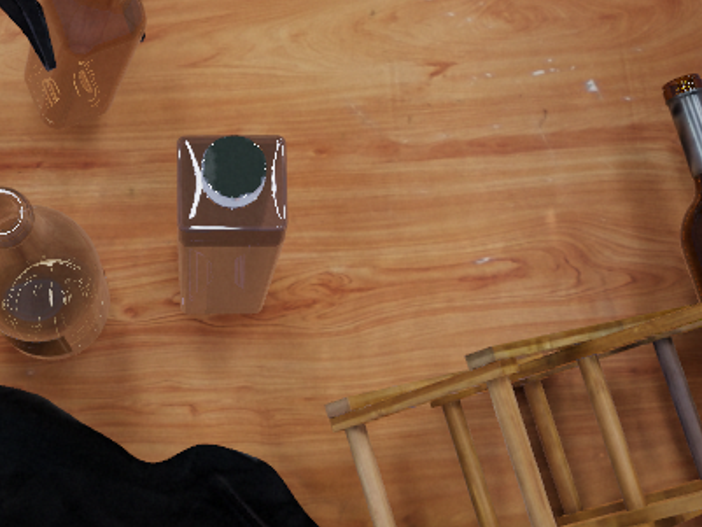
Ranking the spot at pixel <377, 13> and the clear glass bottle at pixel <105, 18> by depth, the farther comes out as the spot at pixel <377, 13>.
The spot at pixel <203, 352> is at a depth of 1043 mm.
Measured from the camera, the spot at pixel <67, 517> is 997 mm away.
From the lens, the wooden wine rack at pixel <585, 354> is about 899 mm away.
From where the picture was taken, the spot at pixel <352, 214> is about 1074 mm away.
